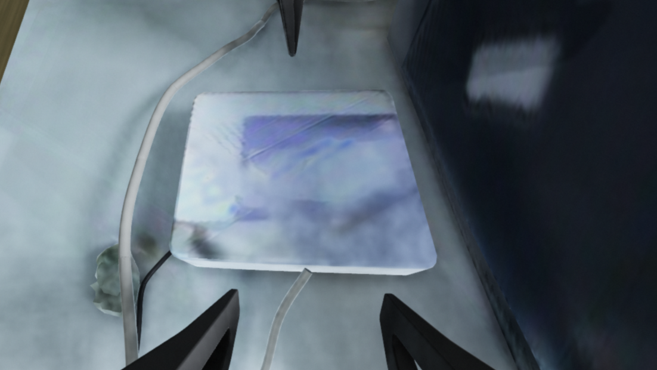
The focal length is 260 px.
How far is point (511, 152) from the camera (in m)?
0.13
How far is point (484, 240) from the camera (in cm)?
15.3
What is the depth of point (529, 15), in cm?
11.2
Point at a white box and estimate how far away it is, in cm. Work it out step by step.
Location: (272, 151)
Endpoints: (180, 174), (416, 183)
Size in the image = √((416 - 180)² + (183 - 174)²) = 236 px
True size ≈ 13.9 cm
Depth = focal length · true size / size in the image = 260 · 13.9 / 236 = 15.3 cm
